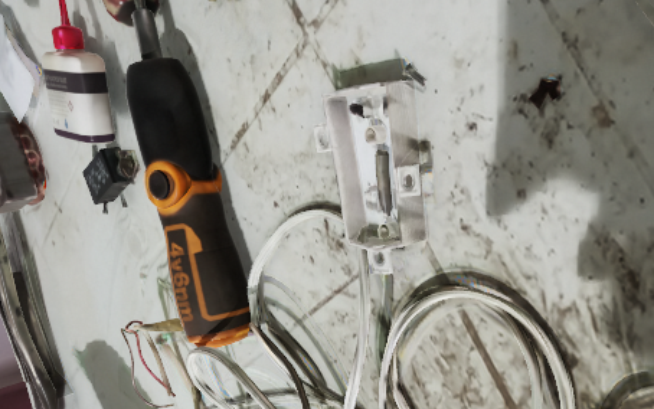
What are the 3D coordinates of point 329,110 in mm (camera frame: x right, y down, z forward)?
(3, -43, 329)

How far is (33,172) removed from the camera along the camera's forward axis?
660 millimetres

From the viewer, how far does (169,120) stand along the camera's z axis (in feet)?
1.356

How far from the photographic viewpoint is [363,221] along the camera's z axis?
33.9cm

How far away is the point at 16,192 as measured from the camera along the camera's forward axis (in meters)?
0.643

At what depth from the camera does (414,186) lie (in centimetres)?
29.4

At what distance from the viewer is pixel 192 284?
410 millimetres

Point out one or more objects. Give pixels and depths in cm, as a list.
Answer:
- copper wound motor stator (9, 179): 64.2 cm
- white plastic box (385, 108): 31.2 cm
- white glue bottle (81, 84): 51.4 cm

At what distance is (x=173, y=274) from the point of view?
41.9 centimetres

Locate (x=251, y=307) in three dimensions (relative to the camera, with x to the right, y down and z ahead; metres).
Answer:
(-0.044, 0.065, 0.424)

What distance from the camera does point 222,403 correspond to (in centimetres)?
45.4
